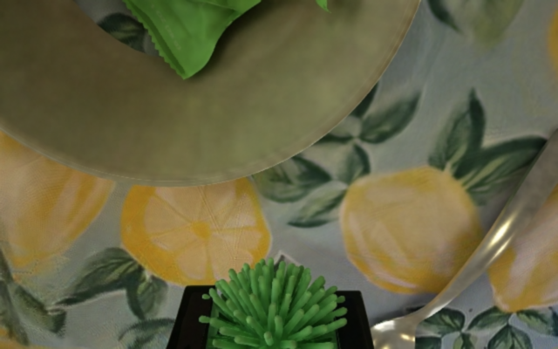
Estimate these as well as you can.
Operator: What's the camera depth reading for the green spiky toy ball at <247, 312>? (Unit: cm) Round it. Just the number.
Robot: 9
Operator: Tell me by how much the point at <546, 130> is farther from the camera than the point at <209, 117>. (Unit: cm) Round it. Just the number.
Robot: 4
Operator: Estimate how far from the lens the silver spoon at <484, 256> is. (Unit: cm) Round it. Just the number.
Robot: 21
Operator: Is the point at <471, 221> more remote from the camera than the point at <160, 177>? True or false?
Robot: True.
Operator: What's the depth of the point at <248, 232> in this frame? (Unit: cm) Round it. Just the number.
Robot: 22
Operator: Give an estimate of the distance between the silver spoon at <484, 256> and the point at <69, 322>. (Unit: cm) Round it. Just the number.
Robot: 21
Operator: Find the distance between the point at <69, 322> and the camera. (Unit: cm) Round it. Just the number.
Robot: 23
